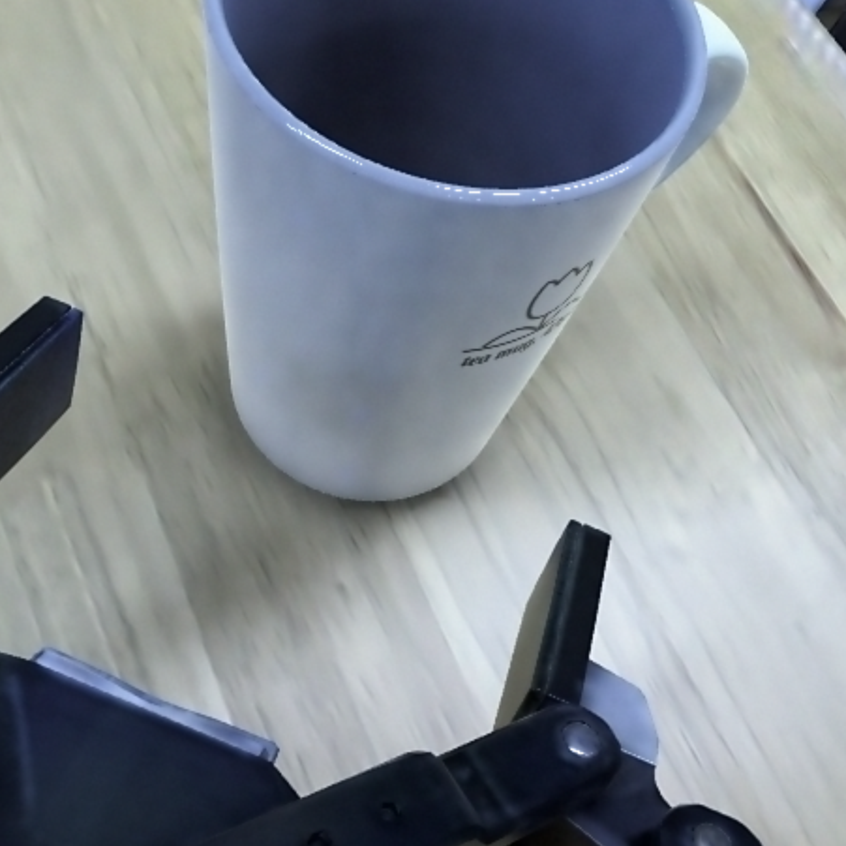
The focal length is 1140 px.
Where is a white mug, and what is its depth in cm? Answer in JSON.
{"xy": [355, 51], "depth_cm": 24.2}
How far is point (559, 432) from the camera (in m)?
0.298
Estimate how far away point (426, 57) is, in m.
0.247
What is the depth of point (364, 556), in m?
0.270
